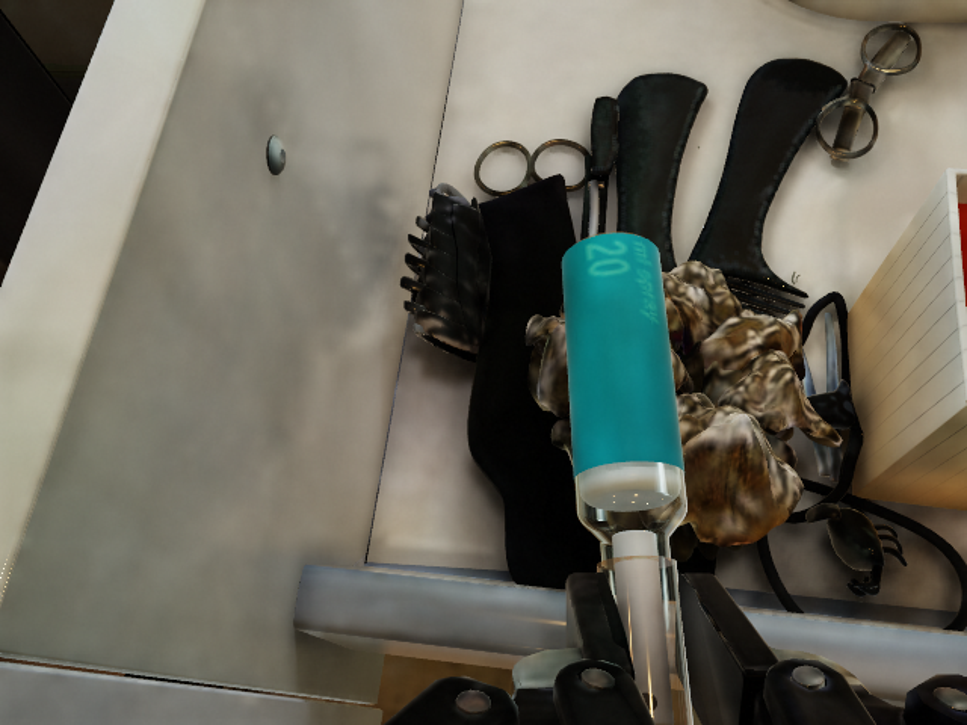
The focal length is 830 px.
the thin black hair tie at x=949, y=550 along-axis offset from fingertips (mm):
101
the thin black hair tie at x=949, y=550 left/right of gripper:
right
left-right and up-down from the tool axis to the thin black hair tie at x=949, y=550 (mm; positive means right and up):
123, -29
